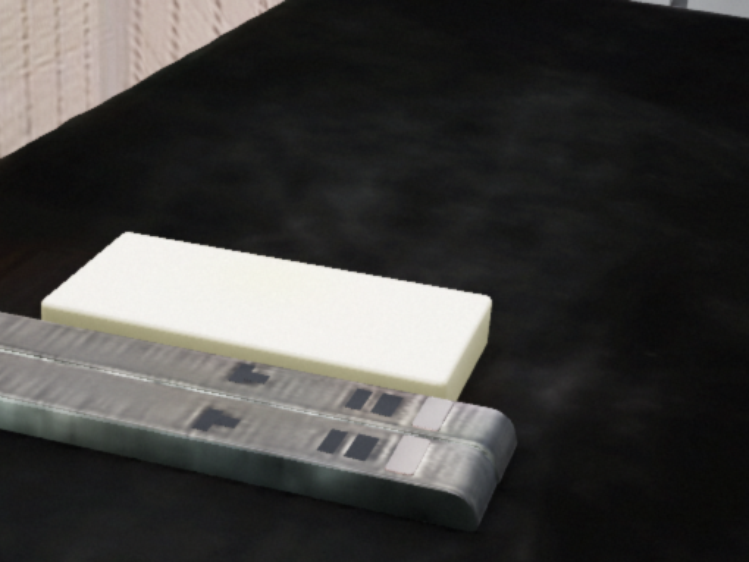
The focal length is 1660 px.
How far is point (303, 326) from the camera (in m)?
0.593
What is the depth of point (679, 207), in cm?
78.0
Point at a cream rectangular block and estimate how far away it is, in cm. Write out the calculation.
Pixel: (223, 319)
Edge pixels: (76, 272), (482, 350)
Apparent size = √((482 − 76)² + (350 − 272)²) = 413 px
Physical size ≈ 15.5 cm
Distance = focal length × physical size ÷ apparent size = 1660 × 15.5 ÷ 413 = 62.3 cm
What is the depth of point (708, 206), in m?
0.784
